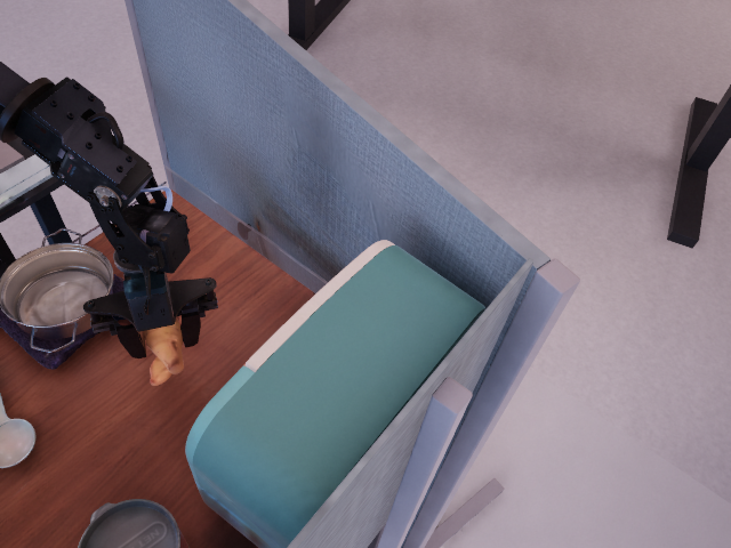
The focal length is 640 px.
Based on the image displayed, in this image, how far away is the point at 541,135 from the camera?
194.6 centimetres

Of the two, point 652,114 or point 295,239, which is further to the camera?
point 652,114

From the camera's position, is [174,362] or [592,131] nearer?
[174,362]

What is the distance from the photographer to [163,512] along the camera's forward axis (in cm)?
43.6

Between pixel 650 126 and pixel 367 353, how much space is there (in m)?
1.888

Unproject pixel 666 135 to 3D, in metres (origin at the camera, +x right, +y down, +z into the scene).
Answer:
(0.943, -0.435, 1.993)

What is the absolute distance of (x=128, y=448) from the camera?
0.541 meters

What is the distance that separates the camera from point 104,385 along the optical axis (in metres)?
0.574

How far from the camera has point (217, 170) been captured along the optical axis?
87.4cm

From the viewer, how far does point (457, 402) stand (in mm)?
392

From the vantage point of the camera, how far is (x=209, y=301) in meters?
0.529

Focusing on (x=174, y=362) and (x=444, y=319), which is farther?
(x=174, y=362)

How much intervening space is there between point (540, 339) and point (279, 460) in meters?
0.220

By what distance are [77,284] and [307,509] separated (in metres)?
0.368

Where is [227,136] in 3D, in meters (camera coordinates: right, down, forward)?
(-0.169, -0.169, 0.783)

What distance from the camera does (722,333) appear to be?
5.080 feet

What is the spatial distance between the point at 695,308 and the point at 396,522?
4.219 feet
